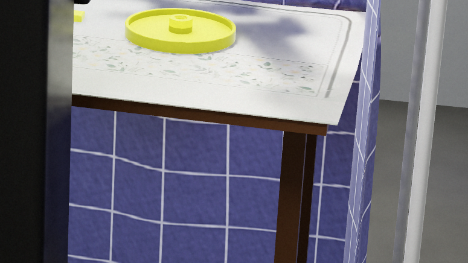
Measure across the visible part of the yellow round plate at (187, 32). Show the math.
Physical size: about 19.0 cm
Edge pixels: (125, 27), (235, 34)
Apparent size = sqrt((235 - 125)^2 + (34 - 27)^2) = 110 px
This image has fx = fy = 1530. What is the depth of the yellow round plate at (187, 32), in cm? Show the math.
Distance from the camera = focal length * physical size / apparent size = 1530 * 19.0 / 110 = 264.3 cm
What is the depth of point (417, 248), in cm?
216.9
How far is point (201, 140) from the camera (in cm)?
301.6
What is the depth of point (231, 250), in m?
3.102
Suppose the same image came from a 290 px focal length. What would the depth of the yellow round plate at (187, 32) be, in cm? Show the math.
Distance from the camera = focal length * physical size / apparent size = 290 * 19.0 / 110 = 50.1 cm
